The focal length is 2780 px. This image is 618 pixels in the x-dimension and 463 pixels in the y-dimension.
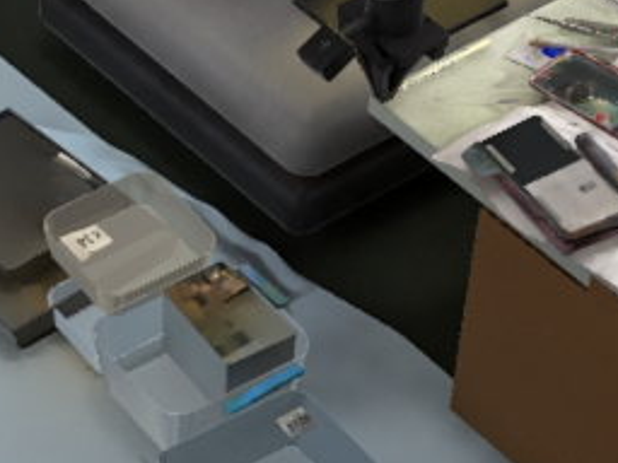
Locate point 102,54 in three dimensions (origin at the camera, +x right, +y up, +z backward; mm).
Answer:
(-238, 205, -3224)

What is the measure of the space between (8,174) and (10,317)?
0.195 metres

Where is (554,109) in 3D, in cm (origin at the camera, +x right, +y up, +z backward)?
(24.8, 12.3, -281.3)

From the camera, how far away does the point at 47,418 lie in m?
2.906

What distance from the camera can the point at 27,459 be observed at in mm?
2862

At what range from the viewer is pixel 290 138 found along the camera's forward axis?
3007mm

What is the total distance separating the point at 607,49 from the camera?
9.488 ft

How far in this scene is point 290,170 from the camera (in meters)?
3.037

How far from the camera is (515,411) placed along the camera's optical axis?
2.858 metres

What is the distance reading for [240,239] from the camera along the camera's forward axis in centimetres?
311.9

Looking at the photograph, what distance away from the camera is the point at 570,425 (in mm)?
2791
